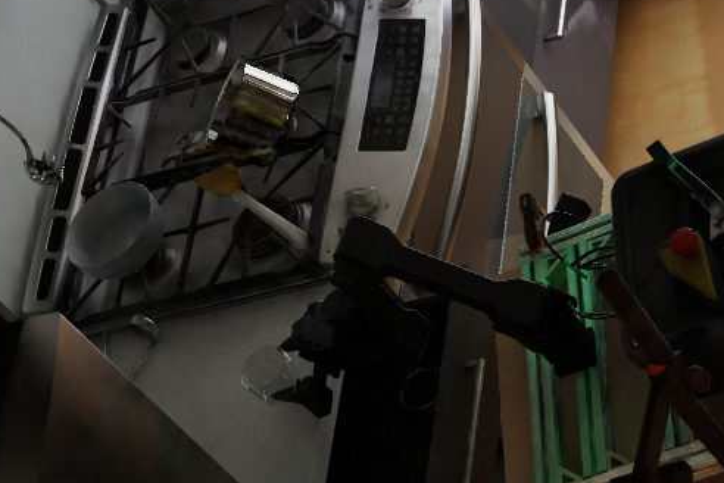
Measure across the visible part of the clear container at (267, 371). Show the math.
True span ≈ 8.2 cm
Opposite edges: (257, 396), (285, 351)
Span in the image = √((285 − 257)² + (396 − 351)²) = 53 px
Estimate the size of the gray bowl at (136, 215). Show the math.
True span ≈ 18.3 cm
Opposite edges: (79, 268), (152, 195)
Span in the image = √((152 − 79)² + (268 − 195)²) = 103 px
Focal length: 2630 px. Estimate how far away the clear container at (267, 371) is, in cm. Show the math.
Distance = focal length × true span ÷ span in the image = 2630 × 8.2 ÷ 53 = 406.9 cm
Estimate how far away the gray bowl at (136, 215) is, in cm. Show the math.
Distance = focal length × true span ÷ span in the image = 2630 × 18.3 ÷ 103 = 467.3 cm
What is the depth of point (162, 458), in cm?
324.6
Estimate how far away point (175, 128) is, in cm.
471.7
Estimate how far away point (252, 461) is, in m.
4.059
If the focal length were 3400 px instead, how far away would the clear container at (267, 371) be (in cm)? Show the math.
Distance = focal length × true span ÷ span in the image = 3400 × 8.2 ÷ 53 = 526.0 cm
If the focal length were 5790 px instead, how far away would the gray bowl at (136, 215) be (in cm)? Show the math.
Distance = focal length × true span ÷ span in the image = 5790 × 18.3 ÷ 103 = 1028.7 cm
